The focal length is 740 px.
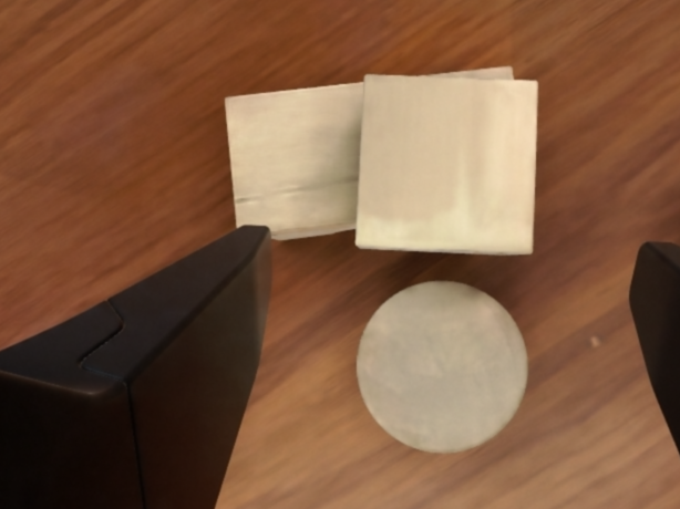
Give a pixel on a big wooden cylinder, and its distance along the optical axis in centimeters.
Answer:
(445, 383), 13.5 centimeters

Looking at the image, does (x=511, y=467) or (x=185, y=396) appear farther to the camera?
(x=511, y=467)

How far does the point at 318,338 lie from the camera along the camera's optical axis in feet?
0.645

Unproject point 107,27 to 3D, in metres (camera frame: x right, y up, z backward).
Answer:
(-0.063, 0.062, -0.200)

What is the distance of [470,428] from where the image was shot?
0.443 ft

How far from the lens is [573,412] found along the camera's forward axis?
19.3 cm

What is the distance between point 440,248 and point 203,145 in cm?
9.6

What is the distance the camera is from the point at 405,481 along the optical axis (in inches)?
7.67

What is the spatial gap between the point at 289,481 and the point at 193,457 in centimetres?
12.1

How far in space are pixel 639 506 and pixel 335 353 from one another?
0.286 feet

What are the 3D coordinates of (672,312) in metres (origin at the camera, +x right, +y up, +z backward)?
(0.043, -0.007, -0.096)

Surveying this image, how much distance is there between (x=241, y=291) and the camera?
92 mm

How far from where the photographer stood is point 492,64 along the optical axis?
196 mm

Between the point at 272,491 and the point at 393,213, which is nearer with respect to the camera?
the point at 393,213

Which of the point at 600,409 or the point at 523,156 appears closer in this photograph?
the point at 523,156

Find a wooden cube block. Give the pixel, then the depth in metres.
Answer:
[442, 179], 0.124 metres

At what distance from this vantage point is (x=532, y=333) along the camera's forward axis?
0.194 metres

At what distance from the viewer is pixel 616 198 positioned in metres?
0.194

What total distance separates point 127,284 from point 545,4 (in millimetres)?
134
